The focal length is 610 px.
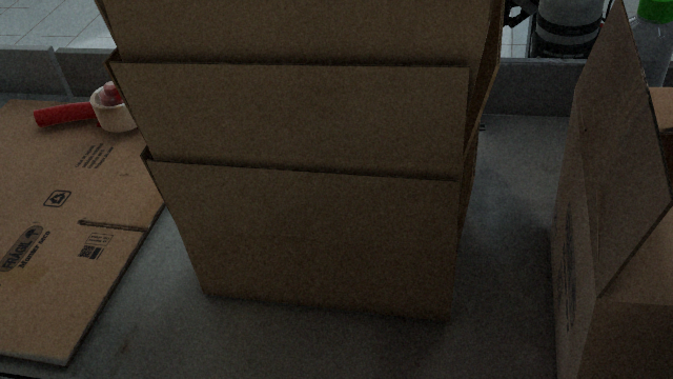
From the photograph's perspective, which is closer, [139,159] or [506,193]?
[506,193]

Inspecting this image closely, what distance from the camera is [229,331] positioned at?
2.563ft

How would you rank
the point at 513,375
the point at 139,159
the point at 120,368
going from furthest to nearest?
the point at 139,159 → the point at 120,368 → the point at 513,375

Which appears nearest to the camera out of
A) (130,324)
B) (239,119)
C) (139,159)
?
(239,119)

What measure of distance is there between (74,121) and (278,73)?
0.763 metres

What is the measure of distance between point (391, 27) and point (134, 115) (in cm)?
28.8

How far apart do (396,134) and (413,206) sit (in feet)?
0.312

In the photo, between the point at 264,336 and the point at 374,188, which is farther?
the point at 264,336

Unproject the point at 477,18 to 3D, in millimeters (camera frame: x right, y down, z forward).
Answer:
(112, -135, 478)

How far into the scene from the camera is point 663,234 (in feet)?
1.600

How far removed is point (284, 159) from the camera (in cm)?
62.6

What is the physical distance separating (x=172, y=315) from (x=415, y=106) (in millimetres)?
463

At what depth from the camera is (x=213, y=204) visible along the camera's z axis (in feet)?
2.283

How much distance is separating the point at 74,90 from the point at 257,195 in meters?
0.751

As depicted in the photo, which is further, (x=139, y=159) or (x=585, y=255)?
(x=139, y=159)

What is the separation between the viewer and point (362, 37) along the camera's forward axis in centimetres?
51.2

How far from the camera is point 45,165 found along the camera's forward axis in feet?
3.492

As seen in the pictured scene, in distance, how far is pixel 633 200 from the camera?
0.447 meters

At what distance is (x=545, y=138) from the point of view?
3.294 ft

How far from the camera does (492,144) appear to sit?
39.57 inches

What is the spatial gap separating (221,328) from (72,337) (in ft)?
0.637

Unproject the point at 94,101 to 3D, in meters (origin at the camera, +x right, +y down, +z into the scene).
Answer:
(-0.435, -0.157, 1.087)

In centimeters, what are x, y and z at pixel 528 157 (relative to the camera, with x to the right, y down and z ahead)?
(30.8, -5.2, 97.3)
